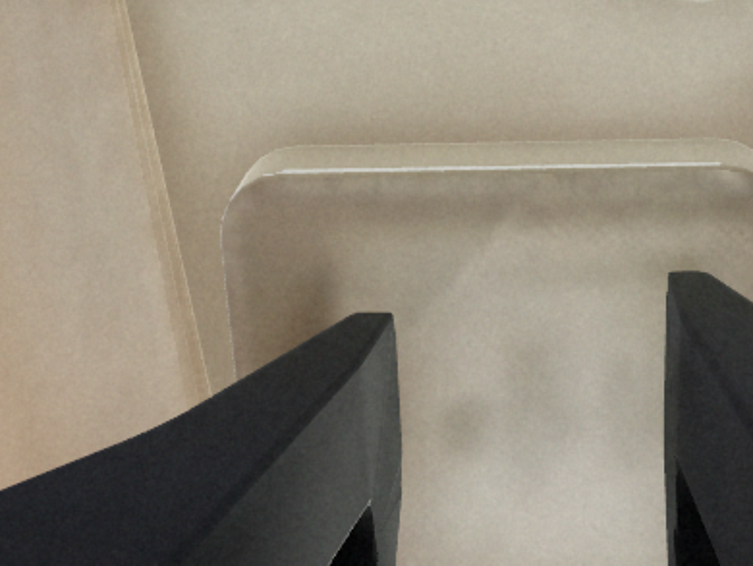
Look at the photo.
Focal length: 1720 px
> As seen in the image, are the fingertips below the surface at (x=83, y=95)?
Yes.
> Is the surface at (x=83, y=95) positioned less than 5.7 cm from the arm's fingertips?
yes
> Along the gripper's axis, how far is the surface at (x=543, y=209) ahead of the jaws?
About 16 mm.
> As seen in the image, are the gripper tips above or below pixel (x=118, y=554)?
Above.
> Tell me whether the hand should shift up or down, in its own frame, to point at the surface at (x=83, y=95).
Up.
